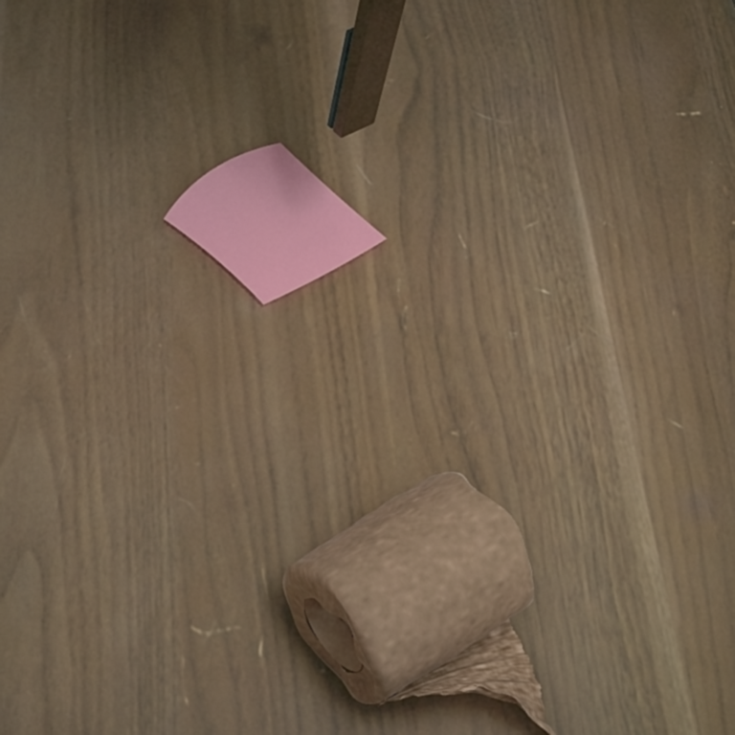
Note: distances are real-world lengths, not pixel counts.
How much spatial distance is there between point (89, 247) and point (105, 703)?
224mm

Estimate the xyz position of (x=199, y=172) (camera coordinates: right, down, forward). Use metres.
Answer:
(-0.080, -0.093, 0.777)

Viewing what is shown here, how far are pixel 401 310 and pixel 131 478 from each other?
0.491 feet

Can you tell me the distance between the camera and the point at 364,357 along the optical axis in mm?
724

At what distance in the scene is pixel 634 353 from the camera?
74.2 centimetres

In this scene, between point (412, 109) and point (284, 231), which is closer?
point (284, 231)

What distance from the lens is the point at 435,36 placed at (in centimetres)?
85.0

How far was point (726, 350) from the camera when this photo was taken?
0.75m

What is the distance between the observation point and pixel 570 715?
24.99 inches

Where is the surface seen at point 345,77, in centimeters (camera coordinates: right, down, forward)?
(-0.9, -12.0, 67.4)

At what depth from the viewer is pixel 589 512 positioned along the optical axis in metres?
0.69

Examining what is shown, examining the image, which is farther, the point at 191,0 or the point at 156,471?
the point at 191,0

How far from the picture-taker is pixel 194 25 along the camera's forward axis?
0.84 m

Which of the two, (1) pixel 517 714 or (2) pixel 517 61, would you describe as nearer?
(1) pixel 517 714

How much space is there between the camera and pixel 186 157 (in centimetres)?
78.2

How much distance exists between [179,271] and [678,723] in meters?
0.29

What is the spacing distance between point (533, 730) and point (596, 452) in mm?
135

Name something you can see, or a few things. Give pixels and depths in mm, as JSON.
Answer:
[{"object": "pink sticky note", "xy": [281, 208], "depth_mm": 763}, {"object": "tan bandage wrap", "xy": [412, 580], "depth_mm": 591}]
